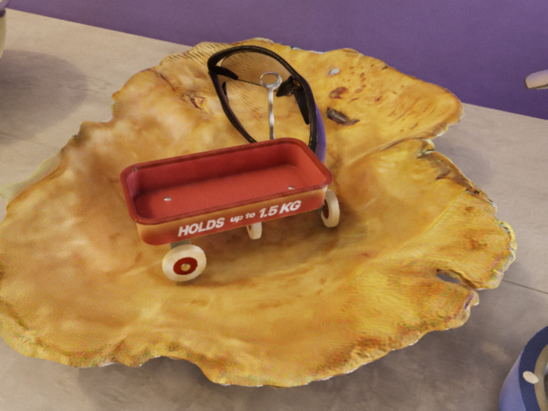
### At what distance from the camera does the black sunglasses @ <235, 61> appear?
36.7cm

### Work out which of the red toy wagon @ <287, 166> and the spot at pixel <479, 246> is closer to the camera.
the spot at pixel <479, 246>

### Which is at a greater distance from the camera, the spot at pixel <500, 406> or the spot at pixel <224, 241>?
the spot at pixel <224, 241>

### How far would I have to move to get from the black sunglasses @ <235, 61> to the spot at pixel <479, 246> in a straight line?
22.9cm

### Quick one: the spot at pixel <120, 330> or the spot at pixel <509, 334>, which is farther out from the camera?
the spot at pixel <509, 334>

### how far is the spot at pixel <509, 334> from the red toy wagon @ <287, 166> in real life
14.4cm

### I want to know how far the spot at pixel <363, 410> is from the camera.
20.8cm

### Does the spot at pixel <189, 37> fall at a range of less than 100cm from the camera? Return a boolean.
true

